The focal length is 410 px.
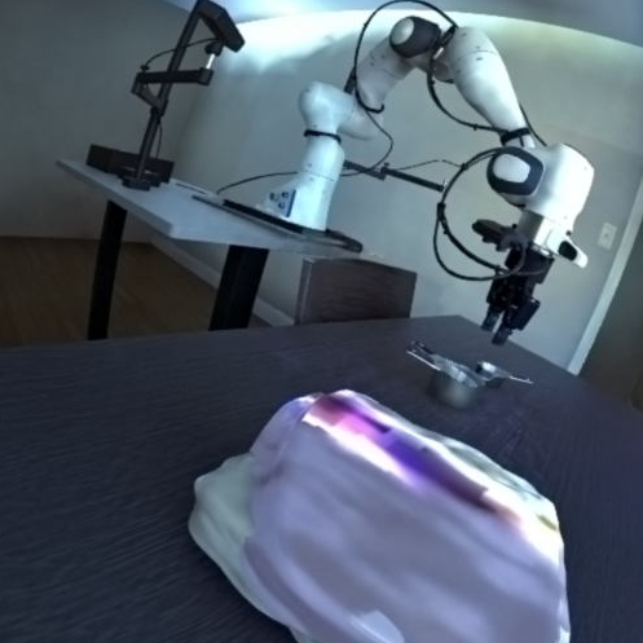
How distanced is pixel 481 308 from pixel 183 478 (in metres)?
1.94

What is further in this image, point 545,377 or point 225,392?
point 545,377

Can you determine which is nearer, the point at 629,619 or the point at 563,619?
the point at 563,619

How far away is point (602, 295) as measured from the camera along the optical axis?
5.149ft

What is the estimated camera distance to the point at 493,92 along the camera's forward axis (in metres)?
0.63

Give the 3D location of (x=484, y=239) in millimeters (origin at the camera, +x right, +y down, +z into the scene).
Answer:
(267, -137, 621)

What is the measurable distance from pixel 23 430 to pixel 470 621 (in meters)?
0.34

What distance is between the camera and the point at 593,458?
541 millimetres

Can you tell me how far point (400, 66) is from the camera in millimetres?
818

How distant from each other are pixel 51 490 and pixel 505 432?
0.57m

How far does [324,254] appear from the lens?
1031 mm

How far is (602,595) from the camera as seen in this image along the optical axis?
9.83 inches

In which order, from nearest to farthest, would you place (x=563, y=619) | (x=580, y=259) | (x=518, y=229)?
(x=563, y=619), (x=580, y=259), (x=518, y=229)

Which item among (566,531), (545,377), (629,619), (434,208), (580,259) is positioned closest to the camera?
(629,619)

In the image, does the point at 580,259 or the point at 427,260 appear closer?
the point at 580,259

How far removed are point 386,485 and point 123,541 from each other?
6.83 inches

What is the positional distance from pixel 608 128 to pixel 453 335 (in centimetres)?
152.3

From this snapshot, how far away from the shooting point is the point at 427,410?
21.51 inches

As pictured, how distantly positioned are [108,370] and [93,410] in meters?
0.07

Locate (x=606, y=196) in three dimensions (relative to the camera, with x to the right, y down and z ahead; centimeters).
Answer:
(134.3, -62.4, 153.6)

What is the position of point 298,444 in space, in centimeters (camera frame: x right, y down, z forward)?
(-1.4, 7.1, 22.7)

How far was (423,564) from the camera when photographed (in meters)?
0.16

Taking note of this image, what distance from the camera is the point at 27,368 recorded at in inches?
13.24
